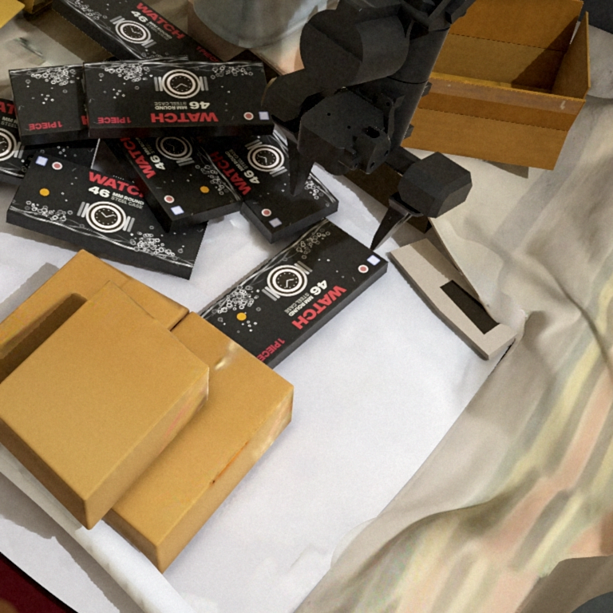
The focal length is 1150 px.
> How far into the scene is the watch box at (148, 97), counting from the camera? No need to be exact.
About 112 cm.
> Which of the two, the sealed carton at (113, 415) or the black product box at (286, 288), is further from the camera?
The black product box.
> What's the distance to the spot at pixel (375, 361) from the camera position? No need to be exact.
About 106 cm.
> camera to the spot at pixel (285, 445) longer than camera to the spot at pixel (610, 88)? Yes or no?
No.
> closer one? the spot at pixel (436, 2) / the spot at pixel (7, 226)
The spot at pixel (436, 2).
